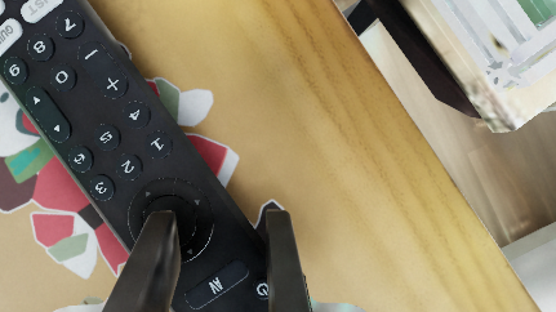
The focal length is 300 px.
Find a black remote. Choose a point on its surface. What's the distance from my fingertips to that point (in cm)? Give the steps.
Where the fingertips would meet: at (222, 238), depth ≈ 8.6 cm
Black remote: at (88, 130), depth ≈ 9.1 cm
Forward = object depth − fingertip depth = 9.1 − 8.6 = 0.5 cm
Right of the fingertips ≈ -4.1 cm
Down from the fingertips ≈ -3.1 cm
Straight-line distance = √(forward² + right² + down²) = √(0.5² + (-4.1)² + (-3.1)²) = 5.2 cm
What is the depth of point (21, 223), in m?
0.106
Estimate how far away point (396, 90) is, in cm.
106.6
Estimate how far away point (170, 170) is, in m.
0.090
